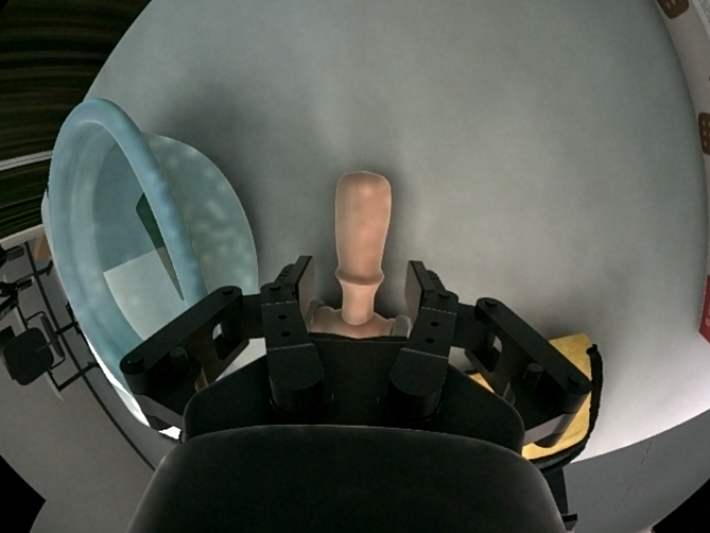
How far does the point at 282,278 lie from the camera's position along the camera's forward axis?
13.6cm

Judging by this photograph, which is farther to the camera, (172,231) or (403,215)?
(403,215)

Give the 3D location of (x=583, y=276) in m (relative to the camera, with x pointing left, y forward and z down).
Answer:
(-0.145, 0.153, 0.007)

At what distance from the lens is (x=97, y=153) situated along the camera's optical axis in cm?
17.6

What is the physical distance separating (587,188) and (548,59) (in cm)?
7.9

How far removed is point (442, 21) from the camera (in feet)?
0.42

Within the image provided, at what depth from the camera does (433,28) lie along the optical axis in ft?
0.43

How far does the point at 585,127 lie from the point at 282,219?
207mm

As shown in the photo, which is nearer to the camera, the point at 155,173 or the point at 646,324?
the point at 155,173

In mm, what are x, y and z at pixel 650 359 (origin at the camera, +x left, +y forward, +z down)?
(-232, 148, 76)

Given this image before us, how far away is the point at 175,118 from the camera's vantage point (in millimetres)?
210

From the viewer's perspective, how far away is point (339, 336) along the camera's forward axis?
0.09 m

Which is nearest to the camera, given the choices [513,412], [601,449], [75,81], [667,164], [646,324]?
[513,412]

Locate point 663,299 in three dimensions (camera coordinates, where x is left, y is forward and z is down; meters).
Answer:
(-0.220, 0.133, 0.026)

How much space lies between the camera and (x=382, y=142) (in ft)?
0.55

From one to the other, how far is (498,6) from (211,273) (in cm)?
22.6

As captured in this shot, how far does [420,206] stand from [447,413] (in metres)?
0.13

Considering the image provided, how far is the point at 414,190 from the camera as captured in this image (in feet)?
0.56

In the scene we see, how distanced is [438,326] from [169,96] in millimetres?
283

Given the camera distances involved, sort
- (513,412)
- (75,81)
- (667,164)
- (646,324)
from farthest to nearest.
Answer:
1. (75,81)
2. (646,324)
3. (667,164)
4. (513,412)

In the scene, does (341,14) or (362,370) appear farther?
(341,14)

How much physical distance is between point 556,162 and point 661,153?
0.08 meters

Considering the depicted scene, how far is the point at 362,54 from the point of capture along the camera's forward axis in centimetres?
15.1
